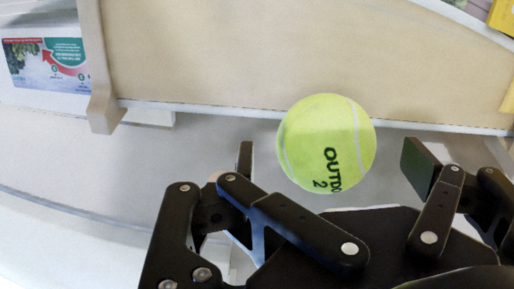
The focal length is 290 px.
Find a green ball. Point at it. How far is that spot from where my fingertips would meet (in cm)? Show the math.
Where the fingertips would meet: at (327, 143), depth ≈ 17.3 cm
Green ball: at (328, 157), depth ≈ 15.9 cm
Forward = object depth - fingertip depth = 15.9 - 17.3 = -1.4 cm
Right of the fingertips ≈ -0.3 cm
Down from the fingertips ≈ 0.6 cm
Total distance = √(forward² + right² + down²) = √((-1.4)² + (-0.3)² + 0.6²) = 1.6 cm
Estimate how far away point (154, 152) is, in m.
0.315
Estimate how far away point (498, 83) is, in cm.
19.3
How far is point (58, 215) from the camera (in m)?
0.206
